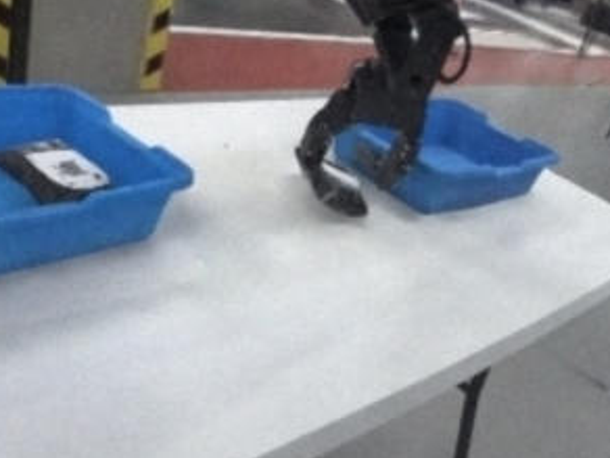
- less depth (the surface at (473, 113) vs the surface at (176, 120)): The surface at (176, 120)
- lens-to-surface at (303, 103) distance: 127.2cm
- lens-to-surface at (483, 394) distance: 195.8cm
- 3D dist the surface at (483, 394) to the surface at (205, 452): 155.8cm
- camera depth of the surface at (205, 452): 52.9cm
